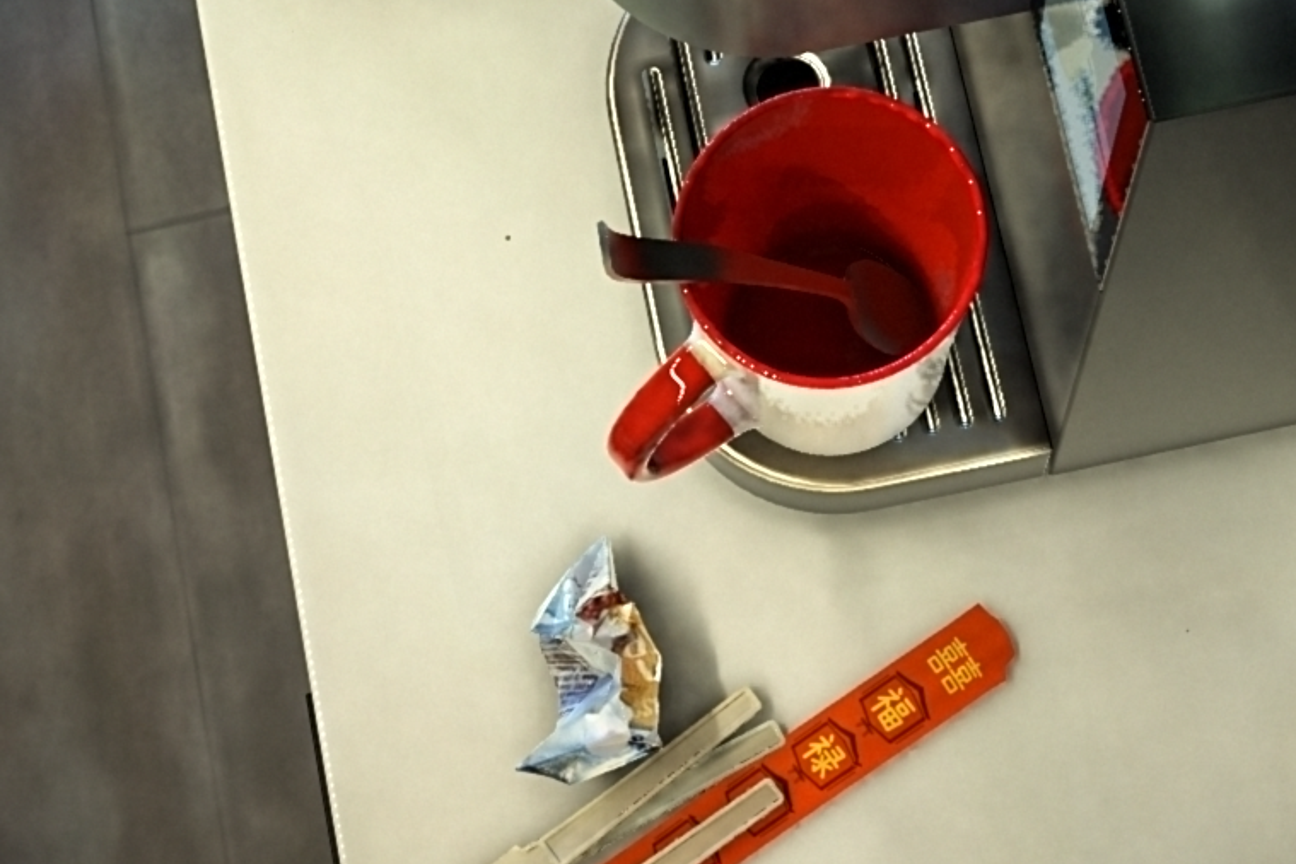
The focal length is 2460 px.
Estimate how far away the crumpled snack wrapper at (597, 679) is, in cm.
79.5
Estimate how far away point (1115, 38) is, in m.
0.537
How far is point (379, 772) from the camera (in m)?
0.805
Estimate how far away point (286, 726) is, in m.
1.669
